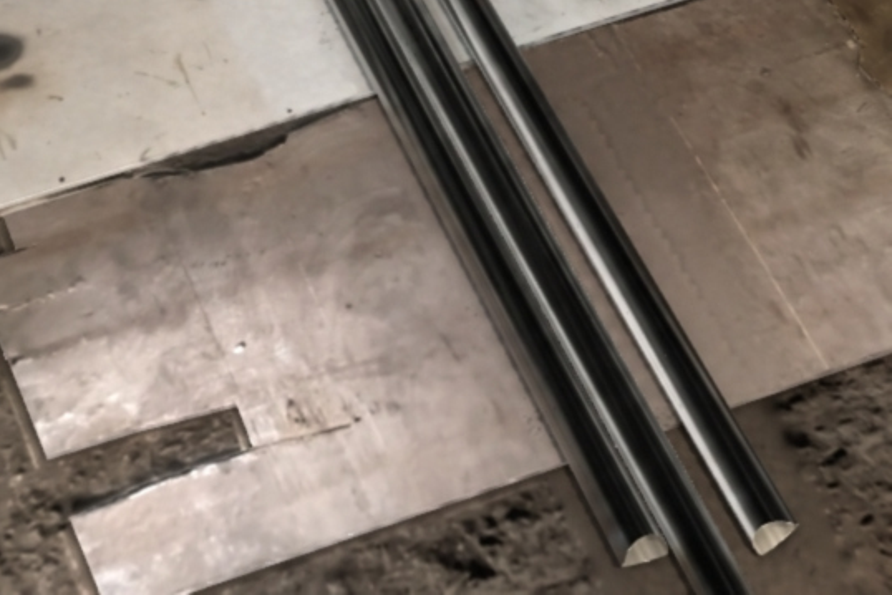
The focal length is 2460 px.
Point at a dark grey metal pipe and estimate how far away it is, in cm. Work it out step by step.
Pixel: (539, 368)
Edges: (426, 187), (464, 167)
Span in pixels = √((464 − 426)² + (187 − 167)²) = 43 px
Actual span ≈ 5.2 cm
Distance = focal length × actual span / span in pixels = 2460 × 5.2 / 43 = 297.5 cm
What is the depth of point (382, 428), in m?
2.73
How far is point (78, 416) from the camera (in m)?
2.75
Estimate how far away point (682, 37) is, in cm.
310.7
